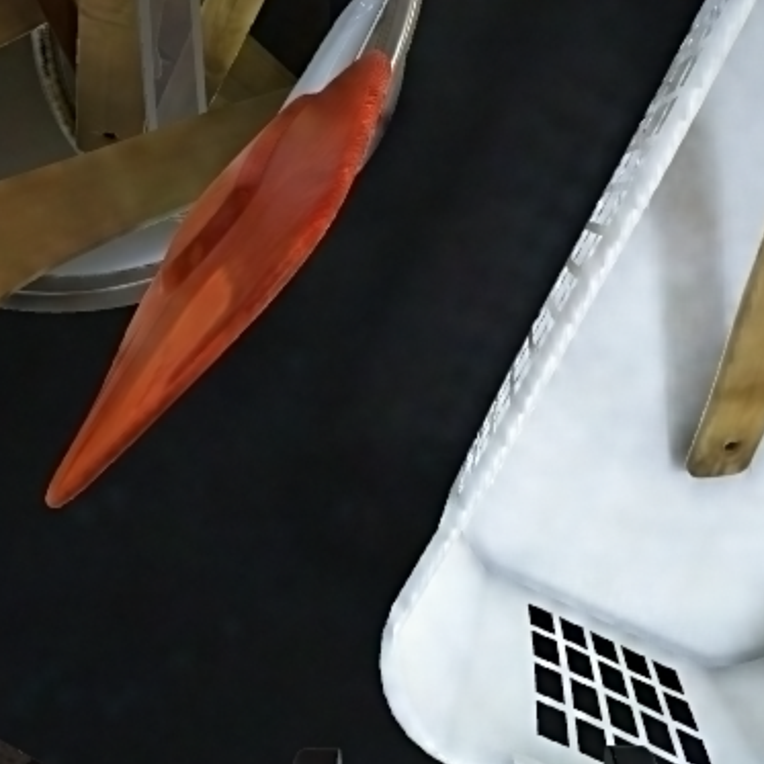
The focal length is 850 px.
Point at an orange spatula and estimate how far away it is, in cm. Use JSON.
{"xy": [252, 242], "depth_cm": 9.4}
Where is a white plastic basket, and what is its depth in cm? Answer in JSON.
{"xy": [586, 441], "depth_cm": 33.6}
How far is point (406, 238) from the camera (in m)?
0.317
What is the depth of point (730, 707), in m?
0.339
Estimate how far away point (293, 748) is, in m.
0.379
